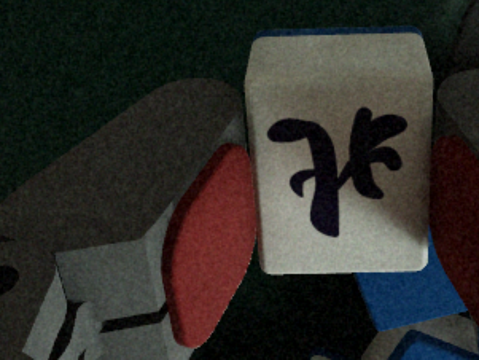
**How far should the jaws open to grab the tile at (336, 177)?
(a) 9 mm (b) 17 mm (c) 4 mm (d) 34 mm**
d

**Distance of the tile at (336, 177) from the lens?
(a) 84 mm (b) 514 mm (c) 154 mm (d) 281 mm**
c

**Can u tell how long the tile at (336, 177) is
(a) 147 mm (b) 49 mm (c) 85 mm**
b

